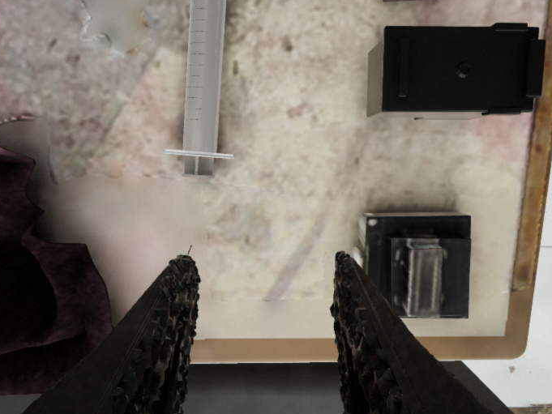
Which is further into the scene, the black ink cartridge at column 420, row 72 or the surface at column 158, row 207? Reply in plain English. The surface at column 158, row 207 sits farther back.
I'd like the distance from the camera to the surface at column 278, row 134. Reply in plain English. Depth: 7.0 inches.
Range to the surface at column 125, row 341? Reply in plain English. I'd say 2.7 inches.
